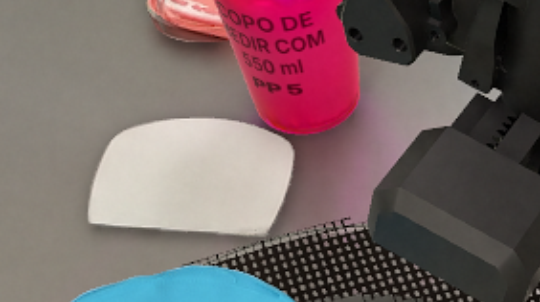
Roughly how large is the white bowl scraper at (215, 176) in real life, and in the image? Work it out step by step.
Physical size ~ 11.1 cm
Opposite edges: (95, 168), (290, 181)
Apparent size = sqrt((290 - 95)**2 + (181 - 168)**2) = 195 px
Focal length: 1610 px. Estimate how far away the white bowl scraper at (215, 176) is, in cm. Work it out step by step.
Depth = focal length * physical size / apparent size = 1610 * 11.1 / 195 = 91.6 cm
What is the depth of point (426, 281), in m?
0.71
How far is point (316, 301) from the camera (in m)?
0.71
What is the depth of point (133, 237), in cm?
86.9
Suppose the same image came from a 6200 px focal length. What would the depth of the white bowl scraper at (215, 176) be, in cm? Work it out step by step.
Depth = focal length * physical size / apparent size = 6200 * 11.1 / 195 = 352.9 cm
